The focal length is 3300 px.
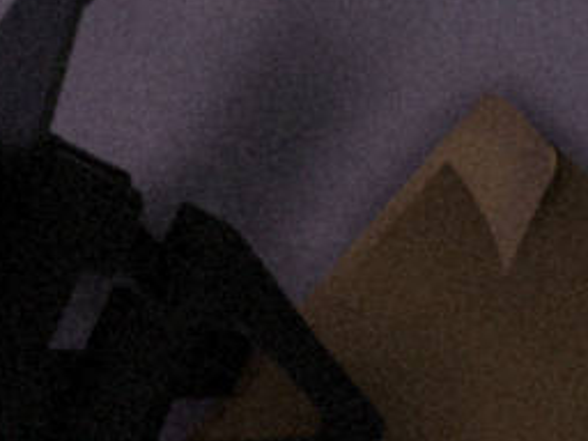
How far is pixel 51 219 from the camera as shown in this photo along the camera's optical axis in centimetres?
68.3

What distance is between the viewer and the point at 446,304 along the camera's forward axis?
790 millimetres

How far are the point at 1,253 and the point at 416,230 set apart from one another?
0.14 meters

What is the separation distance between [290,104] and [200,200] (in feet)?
0.11

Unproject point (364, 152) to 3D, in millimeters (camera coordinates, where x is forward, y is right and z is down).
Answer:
(815, 17, -17)

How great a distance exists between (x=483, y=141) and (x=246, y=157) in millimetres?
61

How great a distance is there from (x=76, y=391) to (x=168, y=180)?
0.430 ft

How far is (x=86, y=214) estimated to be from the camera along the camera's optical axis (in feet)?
2.21

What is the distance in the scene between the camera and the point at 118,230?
0.68 metres

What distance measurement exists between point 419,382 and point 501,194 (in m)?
0.05

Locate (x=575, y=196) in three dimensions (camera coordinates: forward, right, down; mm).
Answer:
(797, 68, -6)

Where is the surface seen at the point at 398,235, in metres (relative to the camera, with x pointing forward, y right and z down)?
(0.793, 0.025, 0.004)

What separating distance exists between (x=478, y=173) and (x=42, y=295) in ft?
0.52

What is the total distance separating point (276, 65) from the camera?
0.82 metres

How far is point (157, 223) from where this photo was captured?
2.674 feet

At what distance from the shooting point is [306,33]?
0.82 metres

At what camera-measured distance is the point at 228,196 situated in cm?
81.5

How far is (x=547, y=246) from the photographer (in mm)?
794
